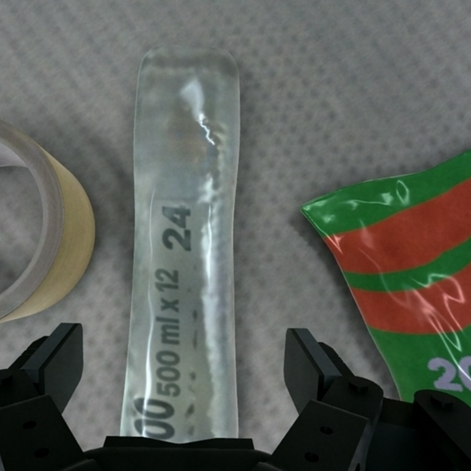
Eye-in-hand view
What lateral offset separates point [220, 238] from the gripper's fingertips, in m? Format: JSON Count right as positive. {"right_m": 0.015}
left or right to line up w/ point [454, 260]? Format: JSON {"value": "right"}
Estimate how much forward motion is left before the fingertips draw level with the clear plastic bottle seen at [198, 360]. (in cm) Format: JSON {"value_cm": 0.7}
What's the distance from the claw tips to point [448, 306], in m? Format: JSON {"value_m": 0.120}
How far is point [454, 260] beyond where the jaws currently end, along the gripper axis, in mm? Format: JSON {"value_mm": 36}
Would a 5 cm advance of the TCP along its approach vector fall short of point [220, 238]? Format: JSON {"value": false}
